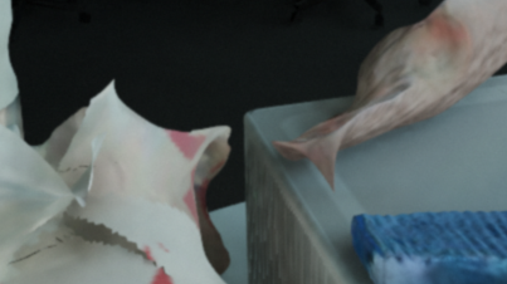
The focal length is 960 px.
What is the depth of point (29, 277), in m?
0.487
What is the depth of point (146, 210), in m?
0.515
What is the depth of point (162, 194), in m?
0.532
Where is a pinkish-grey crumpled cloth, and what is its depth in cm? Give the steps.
Location: (408, 77)
Opposite edges: (381, 40), (435, 115)
Span in pixels = √((435 - 381)² + (115 - 40)²) = 92 px
Physical span ≈ 6.6 cm
Depth = focal length × physical span / span in pixels = 960 × 6.6 / 92 = 68.9 cm
